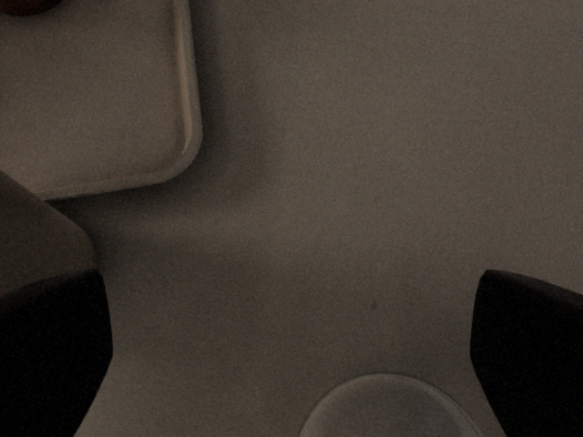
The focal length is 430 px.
The gap between the jaw tips and the spot at pixel (268, 411) is about 140 mm.
The left/right displacement of the spot at pixel (225, 22) relative to the tool tip is 43 mm to the left.
The straight-line distance between the gripper tips and the spot at pixel (283, 139) is 173 mm.
In the gripper's camera frame, the direction toward the spot at pixel (225, 22) is up.
Along the tool axis, the spot at pixel (225, 22) sits beyond the tool tip by 220 mm.
